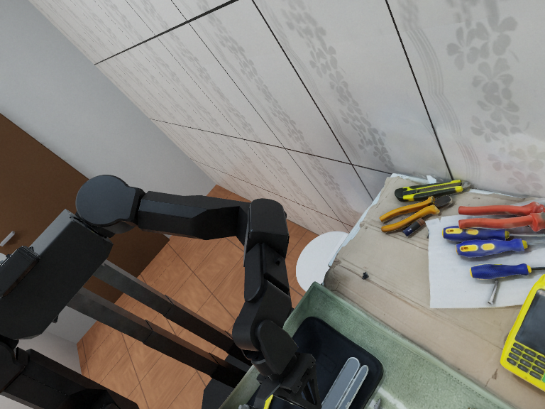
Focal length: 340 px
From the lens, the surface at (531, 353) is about 500 mm away.
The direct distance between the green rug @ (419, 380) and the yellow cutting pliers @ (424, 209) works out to 351 mm.
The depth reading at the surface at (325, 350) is 732 mm.
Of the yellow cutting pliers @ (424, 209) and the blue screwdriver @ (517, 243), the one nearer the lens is the blue screwdriver.
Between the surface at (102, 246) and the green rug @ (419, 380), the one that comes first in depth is the green rug @ (419, 380).
